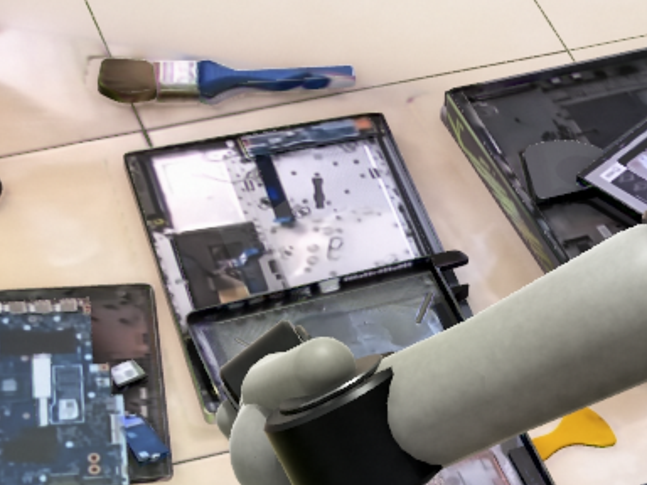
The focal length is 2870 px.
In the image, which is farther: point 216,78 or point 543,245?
point 216,78

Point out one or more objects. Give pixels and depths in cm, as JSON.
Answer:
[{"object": "paint brush", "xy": [142, 88], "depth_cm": 252.0}, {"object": "blue motherboard", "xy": [36, 386], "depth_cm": 222.6}]

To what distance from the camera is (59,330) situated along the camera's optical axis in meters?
2.268

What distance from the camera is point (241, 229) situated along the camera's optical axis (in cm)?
238.2

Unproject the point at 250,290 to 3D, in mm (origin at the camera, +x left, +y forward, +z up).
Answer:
(59, 2328, -39)

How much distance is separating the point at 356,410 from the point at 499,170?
909 millimetres

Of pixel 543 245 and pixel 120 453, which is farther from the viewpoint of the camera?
pixel 543 245

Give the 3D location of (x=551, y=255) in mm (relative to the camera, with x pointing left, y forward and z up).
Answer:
(-186, 2334, -10)

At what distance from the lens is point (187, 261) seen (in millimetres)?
2350

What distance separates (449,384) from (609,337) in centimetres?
8.8

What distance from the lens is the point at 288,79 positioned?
2.536 metres

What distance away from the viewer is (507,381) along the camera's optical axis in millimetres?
1502

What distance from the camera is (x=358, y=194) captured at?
241.8cm

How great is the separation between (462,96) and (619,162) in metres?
0.161

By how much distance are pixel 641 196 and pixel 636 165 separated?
0.125 feet

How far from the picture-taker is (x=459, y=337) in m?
1.520

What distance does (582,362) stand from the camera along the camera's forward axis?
1497 mm

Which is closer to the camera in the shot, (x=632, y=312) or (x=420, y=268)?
(x=632, y=312)
